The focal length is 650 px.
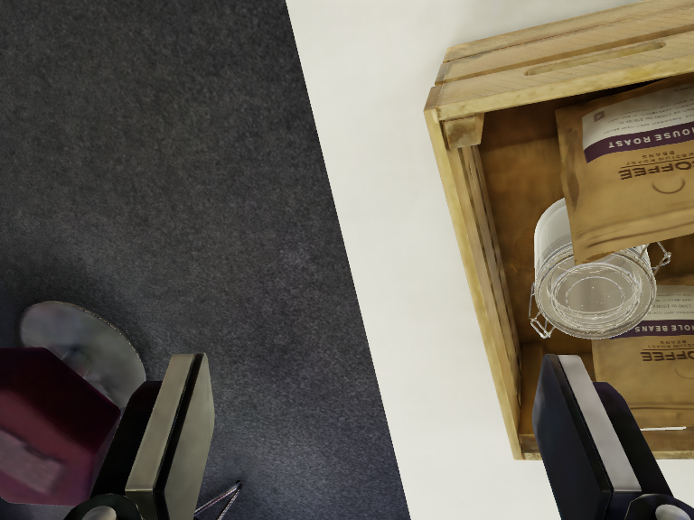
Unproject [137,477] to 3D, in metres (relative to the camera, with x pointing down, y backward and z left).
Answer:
(0.036, -0.108, 0.035)

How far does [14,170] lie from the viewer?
5.551 feet

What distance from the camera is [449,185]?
0.464 metres

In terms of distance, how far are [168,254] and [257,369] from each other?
1.438 feet

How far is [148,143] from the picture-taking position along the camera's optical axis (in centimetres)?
155.2

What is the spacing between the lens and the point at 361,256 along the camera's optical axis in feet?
2.263

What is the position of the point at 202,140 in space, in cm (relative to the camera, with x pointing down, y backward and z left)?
(-27.8, -151.2, 33.5)

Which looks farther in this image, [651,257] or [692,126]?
[651,257]

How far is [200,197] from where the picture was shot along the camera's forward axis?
160.7 centimetres

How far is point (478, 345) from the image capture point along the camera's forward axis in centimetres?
72.2

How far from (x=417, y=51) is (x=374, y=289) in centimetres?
26.4

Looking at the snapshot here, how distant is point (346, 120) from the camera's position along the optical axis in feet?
1.985

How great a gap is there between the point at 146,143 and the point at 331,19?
1.101 m

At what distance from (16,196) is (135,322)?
47.5cm

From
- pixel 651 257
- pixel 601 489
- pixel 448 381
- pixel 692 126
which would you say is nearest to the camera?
pixel 601 489

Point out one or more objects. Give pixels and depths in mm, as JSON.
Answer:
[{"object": "clear glass jar", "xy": [627, 280], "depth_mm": 514}]

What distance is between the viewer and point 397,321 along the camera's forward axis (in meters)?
0.729

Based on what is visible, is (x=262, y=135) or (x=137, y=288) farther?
(x=137, y=288)
